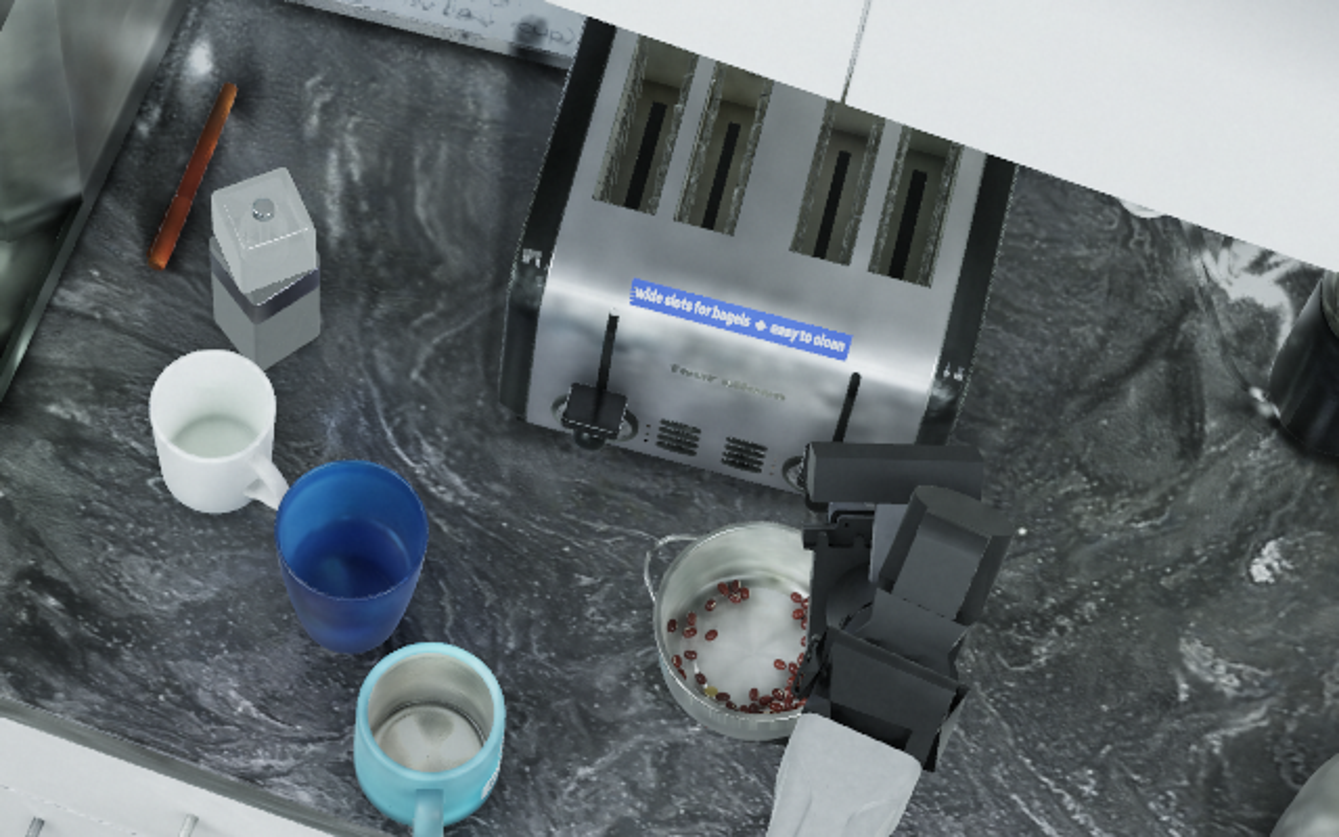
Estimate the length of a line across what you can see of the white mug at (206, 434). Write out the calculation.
Real size ≈ 6.8 cm
Opposite edges: (155, 442), (273, 425)
Apparent size = √((273 − 155)² + (442 − 425)²) = 119 px
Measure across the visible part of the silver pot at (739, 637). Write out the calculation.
Real size ≈ 11.9 cm
Opposite edges: (727, 525), (727, 736)
Apparent size = 736 − 525 = 211 px
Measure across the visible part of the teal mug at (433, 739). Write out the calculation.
Real size ≈ 8.2 cm
Opposite edges: (355, 739), (504, 739)
Apparent size = 504 − 355 = 149 px
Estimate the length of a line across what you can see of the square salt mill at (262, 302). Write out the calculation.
Real size ≈ 6.5 cm
Opposite edges: (213, 302), (320, 302)
Apparent size = 320 − 213 = 107 px
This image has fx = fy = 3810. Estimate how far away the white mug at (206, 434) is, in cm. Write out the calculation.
Distance from the camera = focal length × real size ÷ apparent size = 3810 × 6.8 ÷ 119 = 217.7 cm
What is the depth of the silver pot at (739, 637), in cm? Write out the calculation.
Distance from the camera = focal length × real size ÷ apparent size = 3810 × 11.9 ÷ 211 = 214.9 cm
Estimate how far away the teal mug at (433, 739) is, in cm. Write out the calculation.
Distance from the camera = focal length × real size ÷ apparent size = 3810 × 8.2 ÷ 149 = 209.7 cm
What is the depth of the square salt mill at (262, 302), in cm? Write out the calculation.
Distance from the camera = focal length × real size ÷ apparent size = 3810 × 6.5 ÷ 107 = 231.4 cm
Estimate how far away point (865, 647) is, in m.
1.914
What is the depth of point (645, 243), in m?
2.129
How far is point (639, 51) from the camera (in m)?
2.237
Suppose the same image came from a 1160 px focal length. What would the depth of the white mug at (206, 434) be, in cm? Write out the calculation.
Distance from the camera = focal length × real size ÷ apparent size = 1160 × 6.8 ÷ 119 = 66.3 cm
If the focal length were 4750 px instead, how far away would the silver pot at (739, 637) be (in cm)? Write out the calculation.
Distance from the camera = focal length × real size ÷ apparent size = 4750 × 11.9 ÷ 211 = 267.9 cm
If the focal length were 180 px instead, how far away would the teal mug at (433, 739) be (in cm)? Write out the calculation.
Distance from the camera = focal length × real size ÷ apparent size = 180 × 8.2 ÷ 149 = 9.9 cm
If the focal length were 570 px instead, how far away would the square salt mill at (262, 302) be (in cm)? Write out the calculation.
Distance from the camera = focal length × real size ÷ apparent size = 570 × 6.5 ÷ 107 = 34.6 cm
